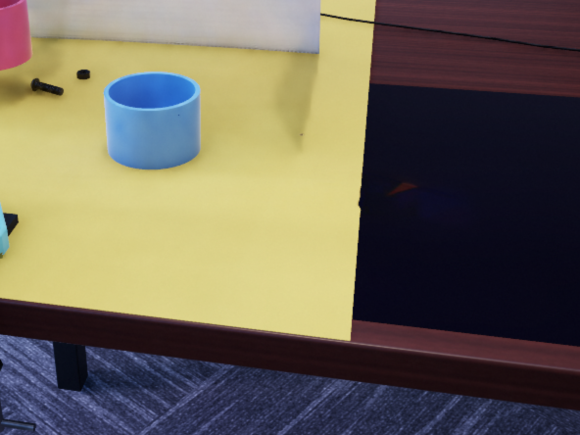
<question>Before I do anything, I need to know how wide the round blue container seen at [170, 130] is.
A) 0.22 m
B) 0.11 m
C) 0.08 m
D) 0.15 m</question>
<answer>C) 0.08 m</answer>
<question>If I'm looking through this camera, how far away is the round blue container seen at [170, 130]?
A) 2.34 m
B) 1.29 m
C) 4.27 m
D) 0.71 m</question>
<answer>D) 0.71 m</answer>
